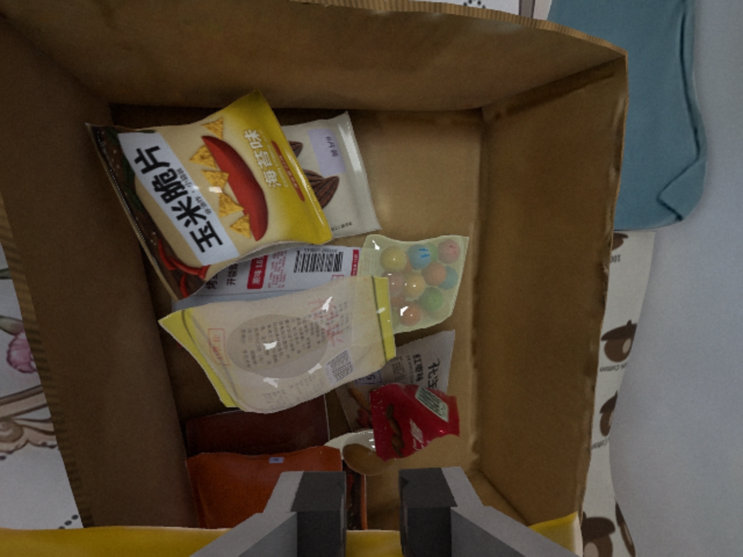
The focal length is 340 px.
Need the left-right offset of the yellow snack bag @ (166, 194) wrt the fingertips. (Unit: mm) Left: 87 mm
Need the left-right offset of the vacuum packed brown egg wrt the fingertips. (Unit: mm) Left: 13 mm
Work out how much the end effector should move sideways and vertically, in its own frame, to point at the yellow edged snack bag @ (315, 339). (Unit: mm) Left: 31 mm / up: 22 mm
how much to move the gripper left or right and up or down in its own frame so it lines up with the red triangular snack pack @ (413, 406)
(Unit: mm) Right: 31 mm / down: 27 mm
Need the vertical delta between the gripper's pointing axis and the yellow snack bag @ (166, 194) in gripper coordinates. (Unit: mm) Up: 91 mm
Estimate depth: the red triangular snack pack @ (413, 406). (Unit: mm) Approximately 225 mm
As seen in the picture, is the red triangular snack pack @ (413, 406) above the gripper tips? Yes
